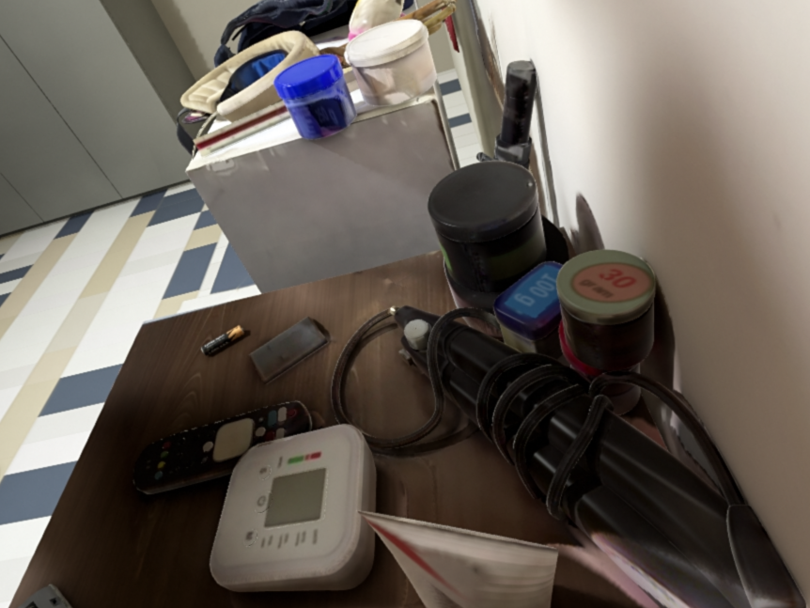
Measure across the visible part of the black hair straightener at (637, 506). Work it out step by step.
Real span ≈ 8.7 cm
Edge pixels: (600, 548), (706, 431)
Span in the image = √((706 − 600)² + (548 − 431)²) = 158 px
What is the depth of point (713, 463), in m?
0.254
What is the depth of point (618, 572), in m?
0.295
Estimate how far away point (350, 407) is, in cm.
43.5
